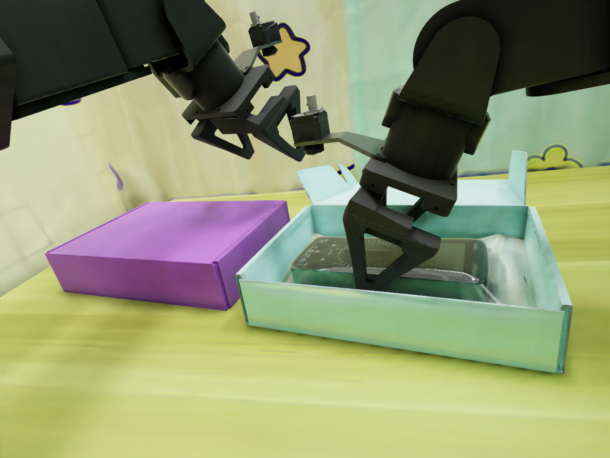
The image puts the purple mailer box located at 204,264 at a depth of 319 mm.
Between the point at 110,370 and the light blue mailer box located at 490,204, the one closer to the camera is the point at 110,370.
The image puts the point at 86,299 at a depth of 394 mm.
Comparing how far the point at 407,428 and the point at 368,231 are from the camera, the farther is the point at 368,231.
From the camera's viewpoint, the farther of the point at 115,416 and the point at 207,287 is the point at 207,287.
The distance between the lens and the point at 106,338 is 324 mm.
